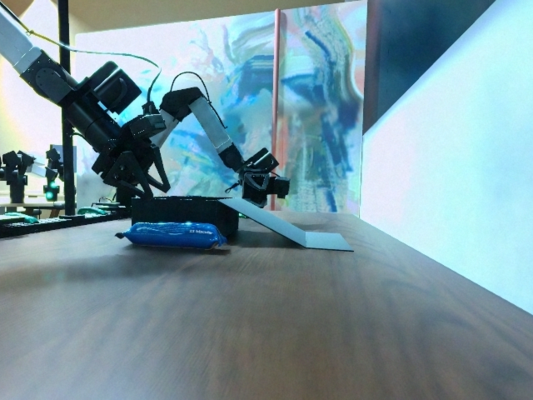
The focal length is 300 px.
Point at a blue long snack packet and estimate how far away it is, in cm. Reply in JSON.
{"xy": [203, 240], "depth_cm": 47.4}
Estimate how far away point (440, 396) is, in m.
0.153
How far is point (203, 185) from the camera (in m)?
1.739
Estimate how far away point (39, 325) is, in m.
0.220
